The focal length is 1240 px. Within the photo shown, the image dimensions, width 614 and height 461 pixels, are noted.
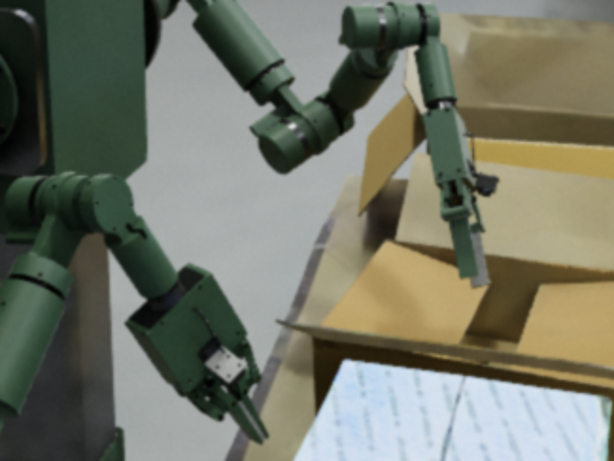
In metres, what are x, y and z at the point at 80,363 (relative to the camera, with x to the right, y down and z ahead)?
(-0.286, 0.169, 1.603)

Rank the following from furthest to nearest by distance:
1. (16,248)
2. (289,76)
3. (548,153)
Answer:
(548,153)
(289,76)
(16,248)

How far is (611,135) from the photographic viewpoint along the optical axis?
2.596 m

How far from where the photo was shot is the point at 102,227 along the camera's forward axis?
1178 millimetres

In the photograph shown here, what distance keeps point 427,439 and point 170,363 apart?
28.3 centimetres

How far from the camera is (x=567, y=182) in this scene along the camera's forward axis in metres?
1.977

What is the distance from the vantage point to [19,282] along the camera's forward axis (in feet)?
3.762

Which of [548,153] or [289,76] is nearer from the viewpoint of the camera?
[289,76]

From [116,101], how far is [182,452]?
194.1cm

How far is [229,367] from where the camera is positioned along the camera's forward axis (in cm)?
129.1

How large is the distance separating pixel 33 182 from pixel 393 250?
82.7 centimetres

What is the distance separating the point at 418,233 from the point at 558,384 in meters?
0.470

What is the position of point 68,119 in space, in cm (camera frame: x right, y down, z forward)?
(-26.7, -12.5, 142.8)

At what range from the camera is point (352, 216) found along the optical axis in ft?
8.254

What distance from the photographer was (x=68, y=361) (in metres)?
1.594

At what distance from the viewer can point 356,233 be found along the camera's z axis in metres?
2.432

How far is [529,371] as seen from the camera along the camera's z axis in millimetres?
1645

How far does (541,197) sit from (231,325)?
81.6 centimetres

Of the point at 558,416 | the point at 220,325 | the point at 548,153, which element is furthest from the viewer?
the point at 548,153

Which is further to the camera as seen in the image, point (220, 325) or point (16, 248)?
point (16, 248)

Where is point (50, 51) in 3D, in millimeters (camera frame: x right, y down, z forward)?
(-274, -191, 1359)

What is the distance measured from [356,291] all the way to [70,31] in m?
0.595
